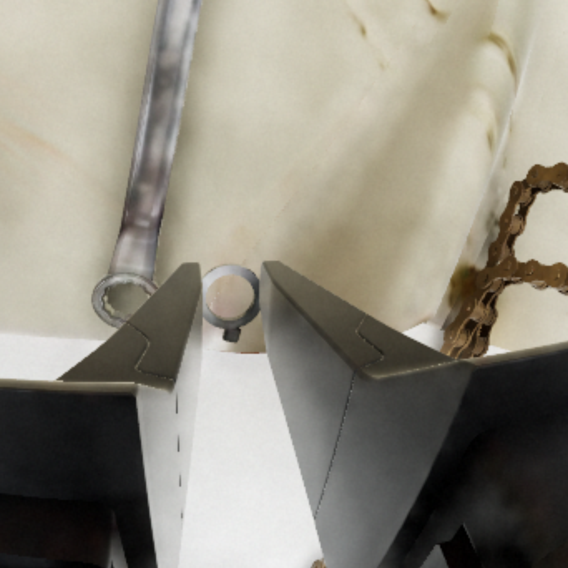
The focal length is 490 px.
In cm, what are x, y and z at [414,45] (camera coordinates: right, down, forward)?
(5.3, -8.9, 16.8)

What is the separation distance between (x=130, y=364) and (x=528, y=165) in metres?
0.195

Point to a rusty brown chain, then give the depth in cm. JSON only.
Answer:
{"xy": [454, 341], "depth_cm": 18.0}

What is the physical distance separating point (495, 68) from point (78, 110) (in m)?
0.142

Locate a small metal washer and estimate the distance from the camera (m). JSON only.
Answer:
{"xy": [230, 332], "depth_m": 0.115}

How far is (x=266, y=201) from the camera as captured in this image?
0.162 meters

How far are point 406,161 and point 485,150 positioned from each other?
26 mm

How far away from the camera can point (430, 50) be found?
0.543 ft

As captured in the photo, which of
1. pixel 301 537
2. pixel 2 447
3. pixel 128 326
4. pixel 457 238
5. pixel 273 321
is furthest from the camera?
pixel 301 537

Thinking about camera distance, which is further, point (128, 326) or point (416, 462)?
point (128, 326)

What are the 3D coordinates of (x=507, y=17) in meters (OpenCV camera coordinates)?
(0.090, -0.096, 0.154)

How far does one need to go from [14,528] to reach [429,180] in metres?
0.131

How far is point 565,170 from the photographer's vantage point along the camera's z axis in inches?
5.85

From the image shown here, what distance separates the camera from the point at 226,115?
6.03 inches

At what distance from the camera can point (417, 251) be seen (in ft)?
0.415

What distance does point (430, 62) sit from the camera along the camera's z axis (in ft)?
0.536

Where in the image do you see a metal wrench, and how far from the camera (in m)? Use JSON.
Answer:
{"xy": [183, 7], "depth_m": 0.124}

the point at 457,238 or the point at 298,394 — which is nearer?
the point at 298,394

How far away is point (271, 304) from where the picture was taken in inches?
3.89

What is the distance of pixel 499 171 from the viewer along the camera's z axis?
187 mm
